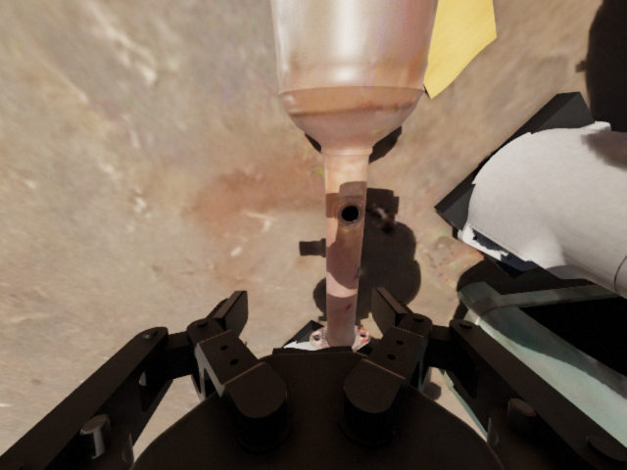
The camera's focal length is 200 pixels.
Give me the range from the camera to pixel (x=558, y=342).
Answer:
281 millimeters
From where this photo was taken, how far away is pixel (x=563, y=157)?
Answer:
196 millimeters
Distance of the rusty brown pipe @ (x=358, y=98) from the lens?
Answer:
128 millimeters
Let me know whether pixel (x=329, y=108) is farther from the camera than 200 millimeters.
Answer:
no
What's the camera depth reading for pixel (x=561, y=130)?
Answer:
224 millimeters
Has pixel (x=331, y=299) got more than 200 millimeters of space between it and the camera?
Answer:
yes
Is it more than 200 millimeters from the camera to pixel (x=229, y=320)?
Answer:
no
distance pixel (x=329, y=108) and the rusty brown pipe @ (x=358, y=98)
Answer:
19 millimeters
